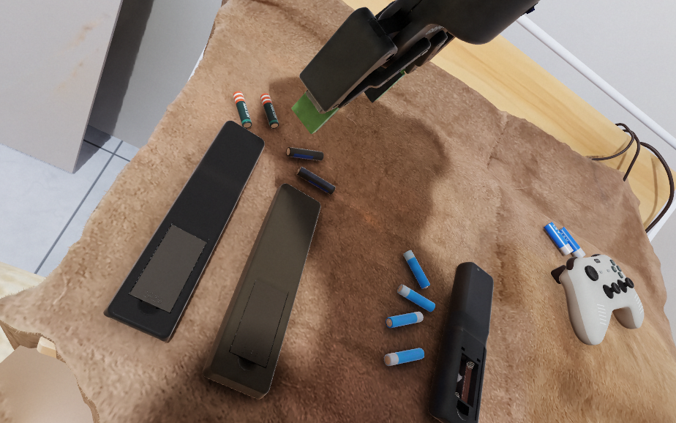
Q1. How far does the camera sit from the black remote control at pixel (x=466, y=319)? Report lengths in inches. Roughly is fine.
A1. Its depth is about 19 in.

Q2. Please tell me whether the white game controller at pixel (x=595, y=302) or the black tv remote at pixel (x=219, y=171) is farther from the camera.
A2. Farther: the white game controller

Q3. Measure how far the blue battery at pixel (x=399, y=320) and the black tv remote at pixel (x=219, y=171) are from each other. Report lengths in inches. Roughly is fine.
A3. I'd say 9 in.

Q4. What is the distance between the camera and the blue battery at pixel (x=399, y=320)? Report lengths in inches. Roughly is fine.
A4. 17 in, roughly.

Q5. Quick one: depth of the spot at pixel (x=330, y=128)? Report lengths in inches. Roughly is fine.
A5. Looks like 22 in.

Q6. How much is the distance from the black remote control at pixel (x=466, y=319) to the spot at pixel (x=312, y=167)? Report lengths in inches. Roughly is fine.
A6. Estimated: 9 in.

